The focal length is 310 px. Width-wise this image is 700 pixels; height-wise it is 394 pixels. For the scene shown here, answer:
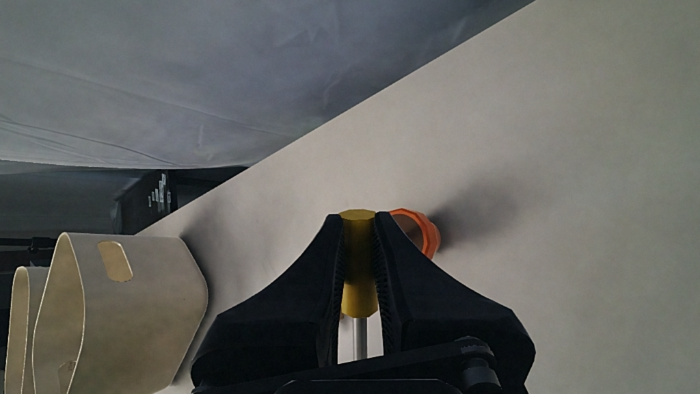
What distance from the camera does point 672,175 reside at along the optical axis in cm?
17.6

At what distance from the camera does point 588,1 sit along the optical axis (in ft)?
0.674

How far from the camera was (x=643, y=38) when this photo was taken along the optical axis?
188mm

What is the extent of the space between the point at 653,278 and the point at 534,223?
65mm

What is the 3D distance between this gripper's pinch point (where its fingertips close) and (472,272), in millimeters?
148

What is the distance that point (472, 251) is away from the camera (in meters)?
0.239

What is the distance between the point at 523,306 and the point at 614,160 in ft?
0.357

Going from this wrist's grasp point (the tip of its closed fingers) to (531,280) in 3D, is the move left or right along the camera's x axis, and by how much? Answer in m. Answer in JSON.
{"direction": "right", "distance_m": 0.120}

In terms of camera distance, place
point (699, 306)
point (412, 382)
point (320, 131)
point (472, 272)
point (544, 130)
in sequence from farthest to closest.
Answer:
point (320, 131)
point (472, 272)
point (544, 130)
point (699, 306)
point (412, 382)

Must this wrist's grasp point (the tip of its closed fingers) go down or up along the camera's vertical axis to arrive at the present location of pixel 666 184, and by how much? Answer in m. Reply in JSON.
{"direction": "up", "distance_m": 0.022}

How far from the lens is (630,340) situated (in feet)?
0.596

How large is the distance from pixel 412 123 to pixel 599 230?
155 millimetres

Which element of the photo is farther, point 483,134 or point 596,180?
point 483,134

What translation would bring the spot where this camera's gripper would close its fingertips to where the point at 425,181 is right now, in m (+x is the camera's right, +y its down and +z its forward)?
(0.060, -0.027, 0.138)

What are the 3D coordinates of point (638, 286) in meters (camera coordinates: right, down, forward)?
(0.166, 0.052, 0.181)

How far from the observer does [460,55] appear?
25.5 centimetres

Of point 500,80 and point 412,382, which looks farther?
point 500,80

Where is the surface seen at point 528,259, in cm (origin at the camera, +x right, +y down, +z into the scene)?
(12.2, 4.3, 21.6)

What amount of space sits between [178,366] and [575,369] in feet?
1.682

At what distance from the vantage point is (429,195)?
262mm

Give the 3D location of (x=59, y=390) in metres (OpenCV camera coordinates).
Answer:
(-0.416, 0.278, 0.451)

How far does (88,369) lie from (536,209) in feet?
1.562

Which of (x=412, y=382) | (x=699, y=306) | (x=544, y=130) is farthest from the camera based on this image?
(x=544, y=130)

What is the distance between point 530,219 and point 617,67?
10.6 cm

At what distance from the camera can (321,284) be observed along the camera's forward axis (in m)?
0.077

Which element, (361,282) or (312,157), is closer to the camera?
(361,282)

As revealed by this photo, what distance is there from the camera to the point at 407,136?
10.98 inches
